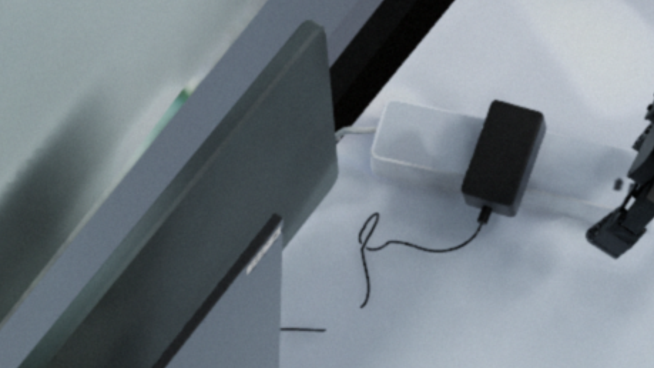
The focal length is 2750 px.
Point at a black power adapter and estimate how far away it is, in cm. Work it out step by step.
Position in the image: (502, 153)
Edges: (481, 222), (521, 106)
Span in pixels = √((521 − 481)² + (222 − 106)²) = 123 px
Actual span ≈ 10.2 cm
Depth = focal length × actual span / span in pixels = 2750 × 10.2 / 123 = 228.0 cm
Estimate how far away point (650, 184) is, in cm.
214.7
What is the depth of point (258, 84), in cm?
208.6
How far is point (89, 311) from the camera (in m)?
1.99
